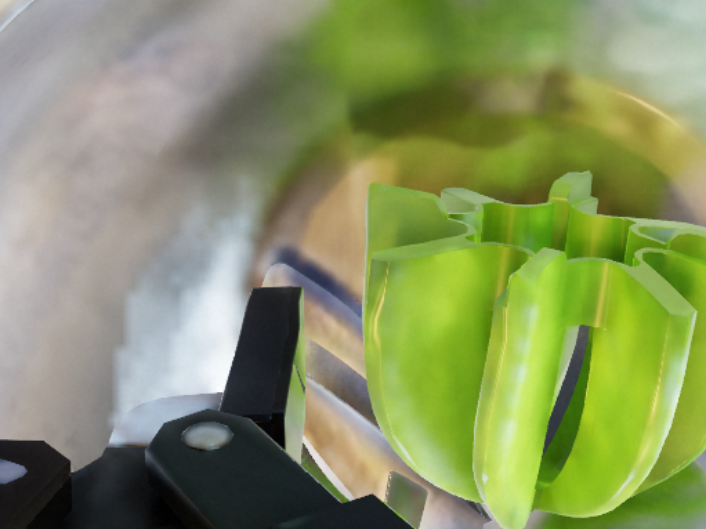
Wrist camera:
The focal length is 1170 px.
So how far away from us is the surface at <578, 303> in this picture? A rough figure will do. The surface at <578, 303> sits about 0.16 meters away.
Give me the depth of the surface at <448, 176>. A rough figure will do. 0.20 meters, roughly.
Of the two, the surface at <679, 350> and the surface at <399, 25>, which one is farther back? Looks like the surface at <399, 25>.
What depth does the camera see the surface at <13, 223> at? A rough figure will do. 0.17 meters.
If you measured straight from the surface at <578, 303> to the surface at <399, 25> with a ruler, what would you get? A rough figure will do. Roughly 0.05 meters in a straight line.
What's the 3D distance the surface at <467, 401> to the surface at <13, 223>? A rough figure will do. The distance is about 0.07 meters.
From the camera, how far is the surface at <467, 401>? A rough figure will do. Roughly 0.18 meters from the viewpoint.
